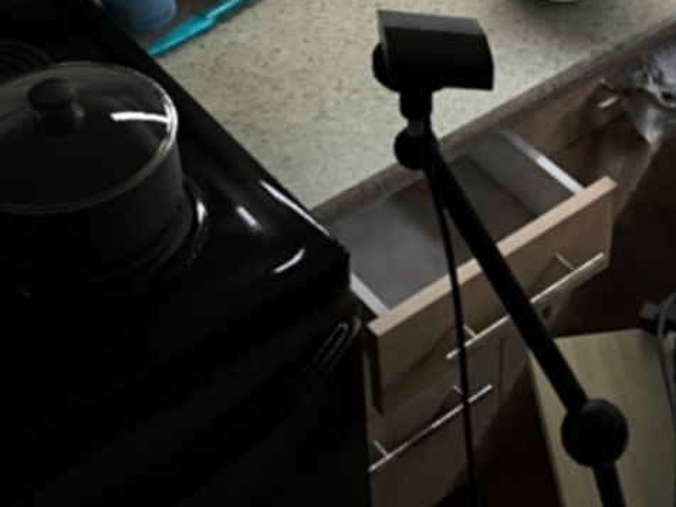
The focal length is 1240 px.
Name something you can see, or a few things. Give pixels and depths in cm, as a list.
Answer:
- glass lid (112, 111): 109.1 cm

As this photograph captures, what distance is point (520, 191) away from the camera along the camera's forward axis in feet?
4.506

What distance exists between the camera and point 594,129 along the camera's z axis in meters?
1.502

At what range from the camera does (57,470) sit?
105.1 centimetres

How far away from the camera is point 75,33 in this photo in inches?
53.01

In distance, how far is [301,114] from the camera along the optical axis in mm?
1308

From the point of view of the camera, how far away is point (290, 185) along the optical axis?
48.84 inches

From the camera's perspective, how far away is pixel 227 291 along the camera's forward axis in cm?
109.0
